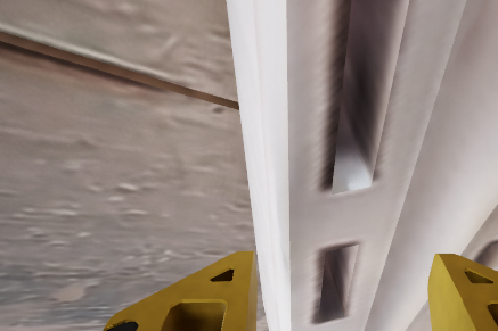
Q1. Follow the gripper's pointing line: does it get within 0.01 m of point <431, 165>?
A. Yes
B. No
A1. B. No

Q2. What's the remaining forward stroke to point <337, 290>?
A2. 0.011 m

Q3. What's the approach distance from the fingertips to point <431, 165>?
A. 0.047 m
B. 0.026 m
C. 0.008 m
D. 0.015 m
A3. B. 0.026 m

